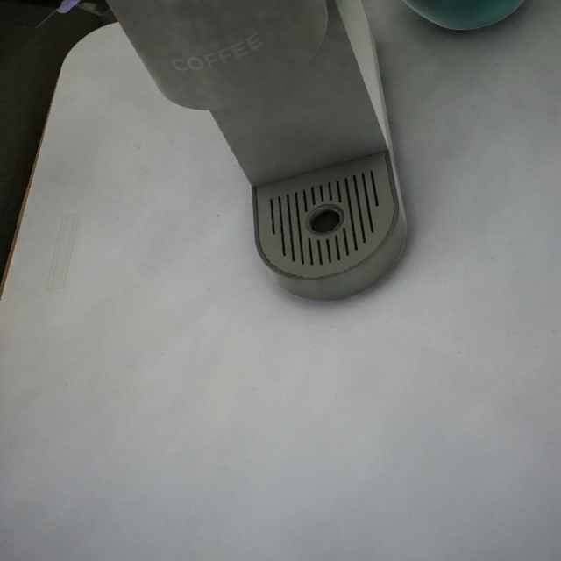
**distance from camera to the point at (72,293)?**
73.8 cm

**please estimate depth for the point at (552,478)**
52.1 cm

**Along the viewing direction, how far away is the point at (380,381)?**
59.5 cm

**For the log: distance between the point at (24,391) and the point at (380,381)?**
28.0 cm

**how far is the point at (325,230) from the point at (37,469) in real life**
26.7 cm

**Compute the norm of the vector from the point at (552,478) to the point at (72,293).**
40.3 cm

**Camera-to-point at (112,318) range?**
70.7 cm

